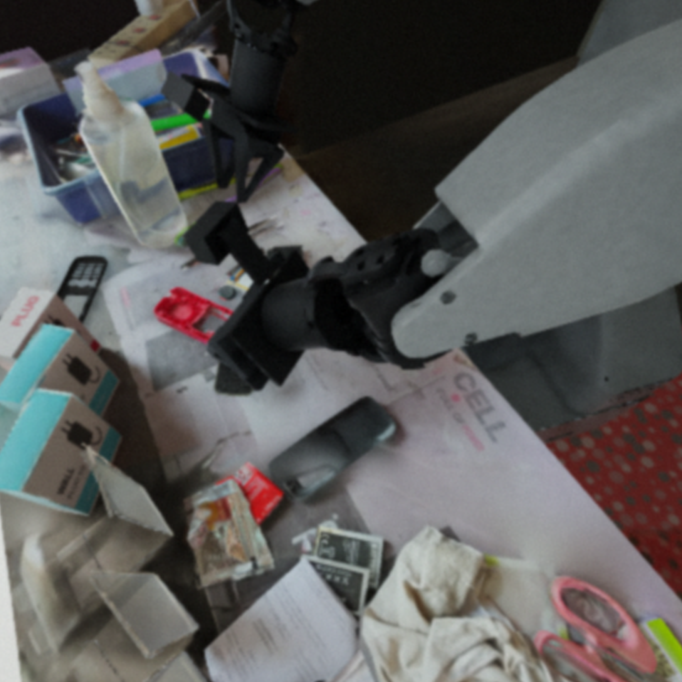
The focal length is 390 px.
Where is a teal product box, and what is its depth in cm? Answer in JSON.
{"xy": [56, 368], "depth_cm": 32.1}
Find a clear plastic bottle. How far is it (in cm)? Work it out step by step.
Location: (128, 180)
Opposite edges: (105, 181), (160, 152)
Apparent size = √((160 − 105)² + (181 − 152)²) = 62 px
True size ≈ 6.9 cm
Depth = focal length × true size / apparent size = 390 × 6.9 / 62 = 43.4 cm
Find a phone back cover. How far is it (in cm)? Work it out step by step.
Location: (313, 472)
Opposite edges: (278, 485), (384, 409)
Apparent size = √((384 − 278)² + (485 − 409)²) = 130 px
True size ≈ 12.1 cm
Depth = focal length × true size / apparent size = 390 × 12.1 / 130 = 36.3 cm
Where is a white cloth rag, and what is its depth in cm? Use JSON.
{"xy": [503, 667], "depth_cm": 24.0}
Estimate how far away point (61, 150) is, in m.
0.60
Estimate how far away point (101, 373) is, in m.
0.38
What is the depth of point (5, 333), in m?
0.34
